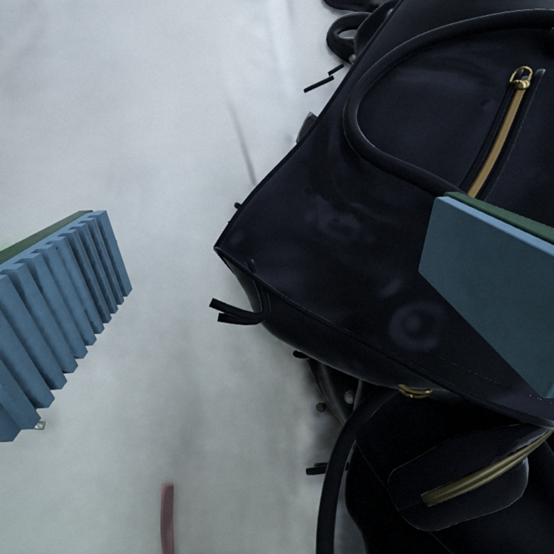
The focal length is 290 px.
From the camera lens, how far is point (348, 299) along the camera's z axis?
16.9 centimetres

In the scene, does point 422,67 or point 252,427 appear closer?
point 422,67

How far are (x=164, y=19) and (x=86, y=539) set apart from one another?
537 millimetres

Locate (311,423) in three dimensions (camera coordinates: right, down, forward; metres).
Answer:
(0.033, 0.140, 0.281)

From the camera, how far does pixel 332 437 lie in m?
0.281

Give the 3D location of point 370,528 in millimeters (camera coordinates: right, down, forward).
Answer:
(51, 138, 161)

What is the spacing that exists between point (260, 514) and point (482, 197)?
302 millimetres

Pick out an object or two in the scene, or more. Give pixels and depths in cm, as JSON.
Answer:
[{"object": "pink ribbon strip", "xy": [165, 527], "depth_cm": 24.5}]

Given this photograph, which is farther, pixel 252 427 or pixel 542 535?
pixel 252 427

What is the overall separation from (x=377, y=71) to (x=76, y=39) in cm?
34.2

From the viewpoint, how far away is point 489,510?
5.38 inches

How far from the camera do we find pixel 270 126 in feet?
1.128

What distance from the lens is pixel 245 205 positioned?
21.5cm

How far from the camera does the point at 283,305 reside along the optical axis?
18.0cm

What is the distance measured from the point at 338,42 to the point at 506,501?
456 millimetres

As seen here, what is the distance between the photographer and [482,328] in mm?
63

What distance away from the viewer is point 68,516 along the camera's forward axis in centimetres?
23.9

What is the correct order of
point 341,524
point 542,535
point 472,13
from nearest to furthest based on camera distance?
point 542,535 < point 472,13 < point 341,524
